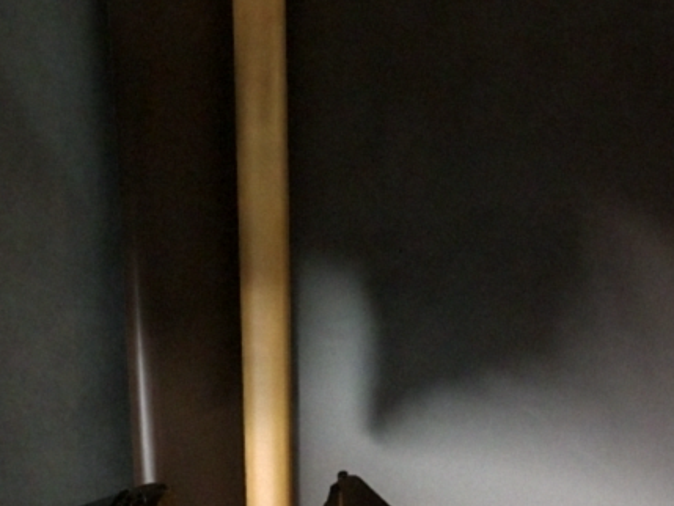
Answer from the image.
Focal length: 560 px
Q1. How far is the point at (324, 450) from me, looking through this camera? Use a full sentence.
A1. The distance between the camera and the point at (324, 450) comes out to 96 mm.

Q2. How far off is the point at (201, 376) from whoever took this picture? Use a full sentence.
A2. The estimated depth of the point at (201, 376) from the camera is 93 mm.

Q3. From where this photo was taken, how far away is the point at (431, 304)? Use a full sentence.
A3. From where the picture was taken, the point at (431, 304) is about 85 mm away.

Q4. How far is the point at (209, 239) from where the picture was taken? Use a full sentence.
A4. From the viewpoint of this photo, the point at (209, 239) is 91 mm away.

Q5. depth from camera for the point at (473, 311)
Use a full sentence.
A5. The distance between the camera and the point at (473, 311) comes out to 83 mm.

